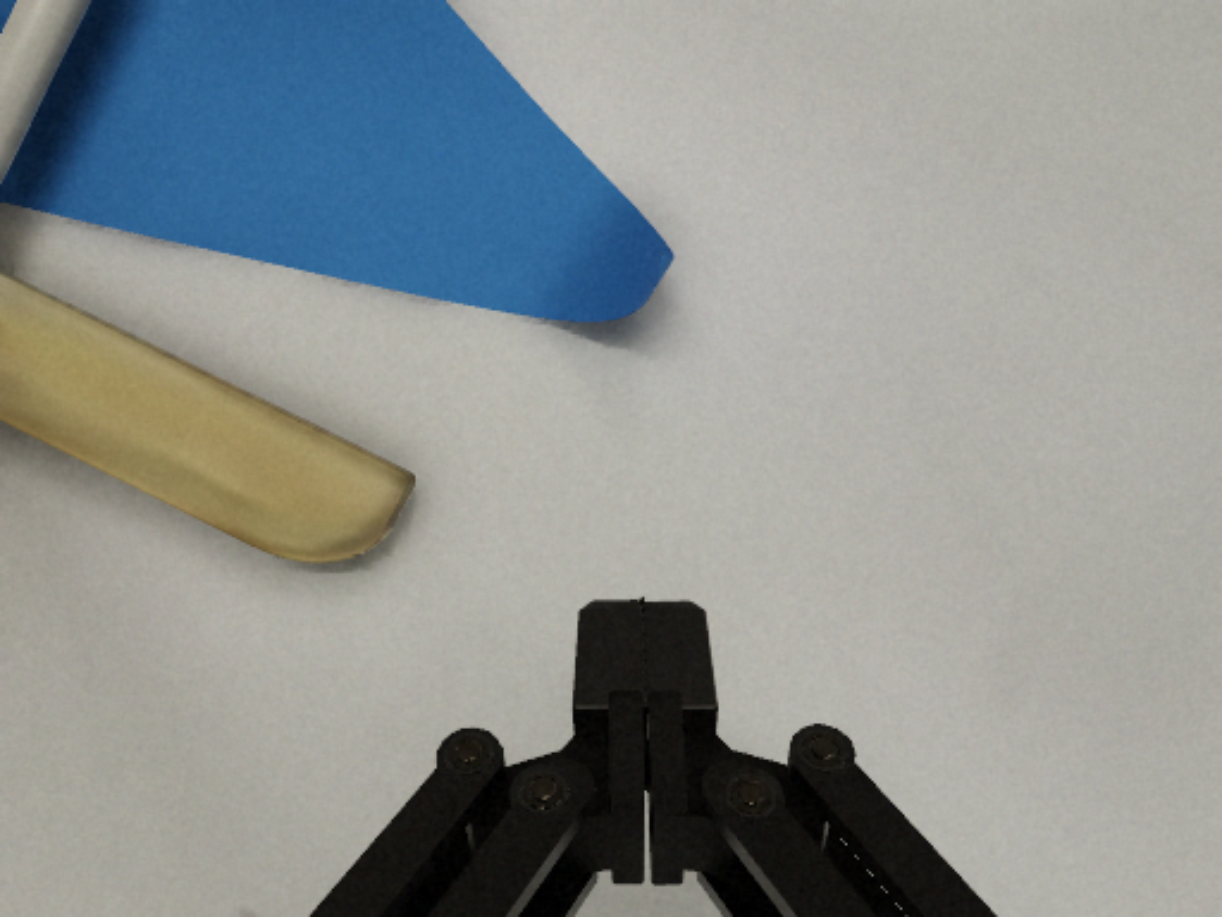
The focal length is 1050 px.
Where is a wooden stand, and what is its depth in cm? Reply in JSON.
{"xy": [201, 471], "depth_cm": 23.7}
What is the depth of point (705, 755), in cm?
12.2
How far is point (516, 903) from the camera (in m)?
0.105
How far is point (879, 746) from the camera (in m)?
0.247
